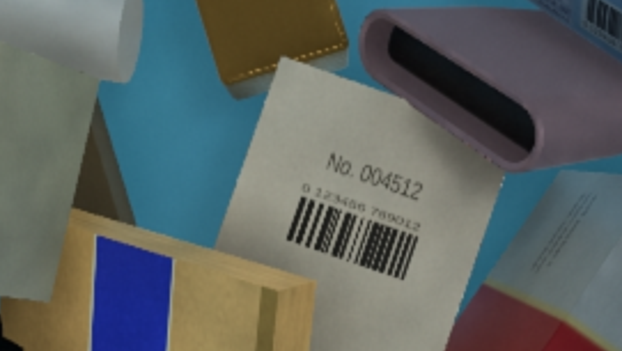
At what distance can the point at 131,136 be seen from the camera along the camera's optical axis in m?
0.257

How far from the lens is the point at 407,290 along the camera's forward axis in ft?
0.689

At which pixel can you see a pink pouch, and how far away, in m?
[462,58], 0.199 m

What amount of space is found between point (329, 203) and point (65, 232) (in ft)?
0.177

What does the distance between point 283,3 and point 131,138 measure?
54mm

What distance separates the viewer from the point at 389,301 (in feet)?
0.689

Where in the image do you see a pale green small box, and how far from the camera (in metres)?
[8, 157], 0.201 metres

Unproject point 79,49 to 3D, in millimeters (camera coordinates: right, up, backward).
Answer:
(-48, 26, -220)

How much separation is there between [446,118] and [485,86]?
10 millimetres

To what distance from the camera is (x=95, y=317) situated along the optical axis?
8.33 inches

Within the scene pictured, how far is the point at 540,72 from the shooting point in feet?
0.660

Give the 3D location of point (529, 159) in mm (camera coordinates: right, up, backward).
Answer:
(40, 3, -188)

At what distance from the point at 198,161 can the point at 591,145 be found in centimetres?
10.1

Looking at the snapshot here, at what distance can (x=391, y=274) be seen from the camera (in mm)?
210

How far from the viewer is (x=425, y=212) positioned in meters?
0.211

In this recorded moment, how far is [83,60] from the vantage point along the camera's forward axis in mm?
222
